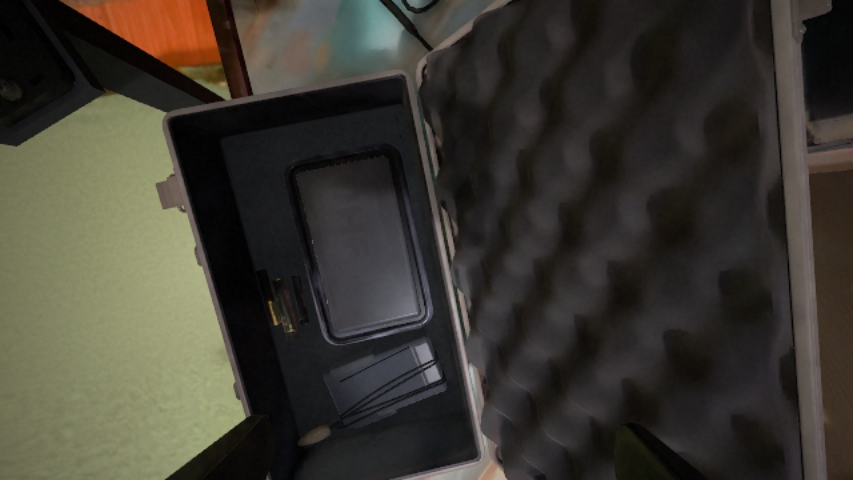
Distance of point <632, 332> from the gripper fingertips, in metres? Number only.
0.091
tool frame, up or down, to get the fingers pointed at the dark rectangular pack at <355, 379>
down
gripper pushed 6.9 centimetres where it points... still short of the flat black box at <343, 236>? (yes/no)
yes
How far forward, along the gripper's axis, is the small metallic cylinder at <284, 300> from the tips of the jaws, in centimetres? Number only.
15.2
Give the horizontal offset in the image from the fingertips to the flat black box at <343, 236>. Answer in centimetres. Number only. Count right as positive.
-7.1
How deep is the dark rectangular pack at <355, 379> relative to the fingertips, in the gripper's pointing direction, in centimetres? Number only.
13.2
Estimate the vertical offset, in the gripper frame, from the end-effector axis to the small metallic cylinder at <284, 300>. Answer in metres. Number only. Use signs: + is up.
-0.060
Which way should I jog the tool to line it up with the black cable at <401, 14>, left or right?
left
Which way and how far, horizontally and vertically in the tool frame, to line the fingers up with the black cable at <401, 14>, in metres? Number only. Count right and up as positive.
[-0.031, 0.145]
